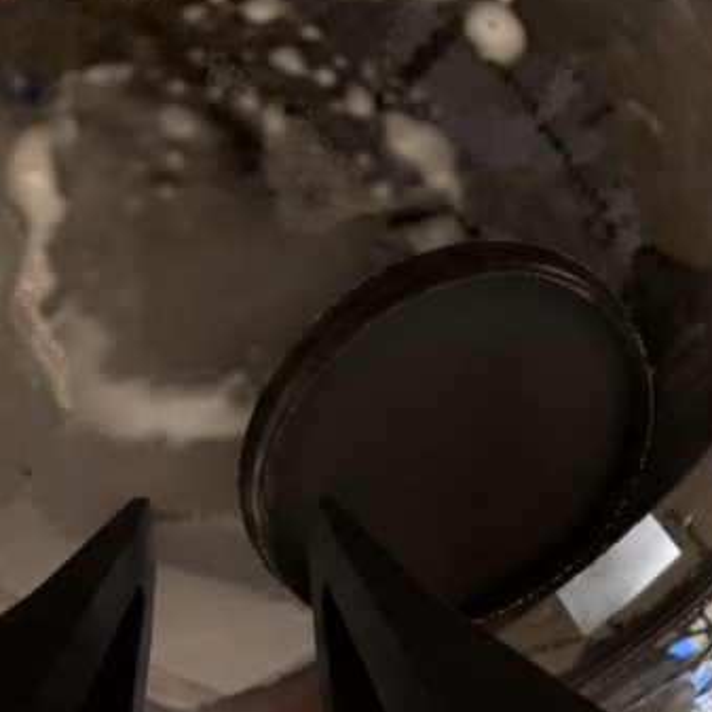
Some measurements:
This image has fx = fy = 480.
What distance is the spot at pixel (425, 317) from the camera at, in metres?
About 0.09 m
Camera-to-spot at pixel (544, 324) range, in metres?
About 0.10 m
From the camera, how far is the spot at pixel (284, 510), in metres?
About 0.10 m
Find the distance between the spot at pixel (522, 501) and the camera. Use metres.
About 0.12 m
